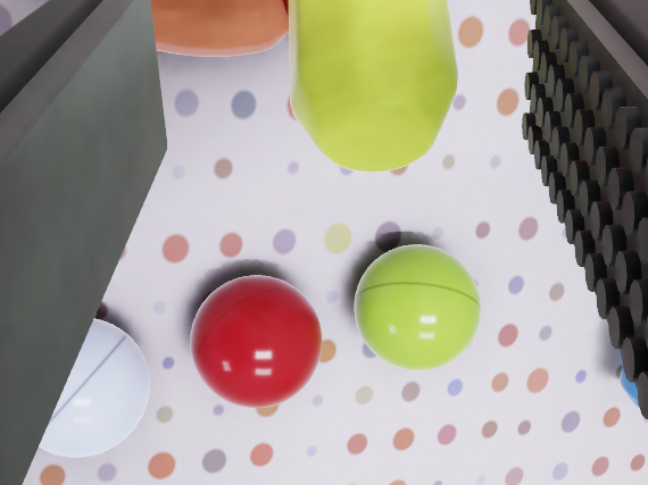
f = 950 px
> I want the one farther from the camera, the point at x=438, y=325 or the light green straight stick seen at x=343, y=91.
the point at x=438, y=325
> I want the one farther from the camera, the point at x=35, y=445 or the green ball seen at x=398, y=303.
the green ball seen at x=398, y=303
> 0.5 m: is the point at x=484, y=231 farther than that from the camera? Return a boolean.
false
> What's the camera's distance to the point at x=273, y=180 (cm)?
approx. 25.6 cm
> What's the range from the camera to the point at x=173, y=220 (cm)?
approx. 25.1 cm
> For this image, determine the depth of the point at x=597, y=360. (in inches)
approx. 12.4 in
